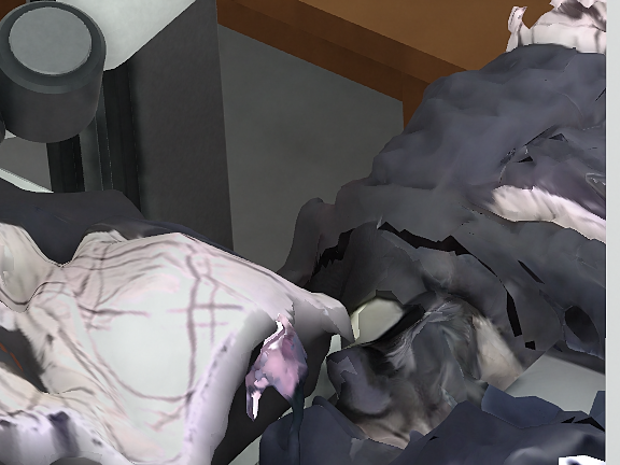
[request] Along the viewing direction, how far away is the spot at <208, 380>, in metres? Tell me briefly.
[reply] Close to 1.83m.
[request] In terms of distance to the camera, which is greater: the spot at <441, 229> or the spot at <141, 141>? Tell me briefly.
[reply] Looks like the spot at <141, 141>.
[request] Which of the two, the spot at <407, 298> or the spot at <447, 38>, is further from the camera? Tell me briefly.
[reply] The spot at <447, 38>, by depth.
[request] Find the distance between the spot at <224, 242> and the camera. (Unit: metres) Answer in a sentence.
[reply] It's 2.69m away.
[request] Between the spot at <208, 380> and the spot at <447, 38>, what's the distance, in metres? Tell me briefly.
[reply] Somewhere around 0.97m.
